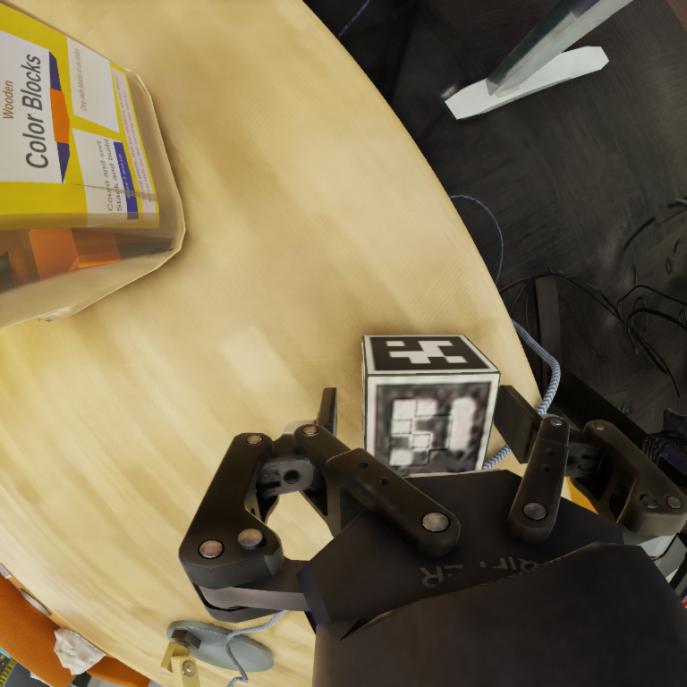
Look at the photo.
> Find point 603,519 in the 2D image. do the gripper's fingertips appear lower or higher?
The gripper's fingertips are higher in the 2D image.
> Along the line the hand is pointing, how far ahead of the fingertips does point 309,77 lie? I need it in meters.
I'd say 0.020m.
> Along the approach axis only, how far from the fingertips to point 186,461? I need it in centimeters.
Approximately 2.2cm.
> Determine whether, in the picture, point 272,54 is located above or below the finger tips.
In the picture, point 272,54 is above the finger tips.
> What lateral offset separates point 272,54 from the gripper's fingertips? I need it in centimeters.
Just about 7.4cm left.
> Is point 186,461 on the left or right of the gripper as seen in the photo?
Left, as far as I can tell.
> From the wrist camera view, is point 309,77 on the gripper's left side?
yes
